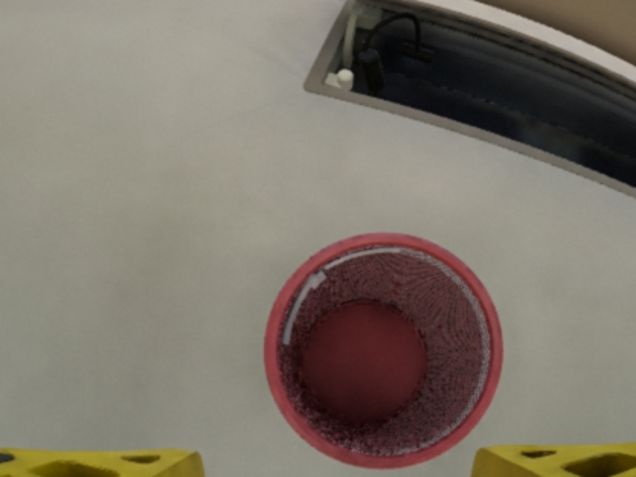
Quick sanity check: point column 148, row 336 more than 20 inches out from the camera? Return a boolean.
Answer:
false
Find the depth of point column 29, row 403.
Answer:
It's 8.7 inches away.
What's the camera's distance to point column 536, row 334?
Answer:
The depth is 9.3 inches.
How much distance lies between point column 536, row 334 and the cup near column 336, row 352, point to point?
Answer:
roughly 5.3 inches
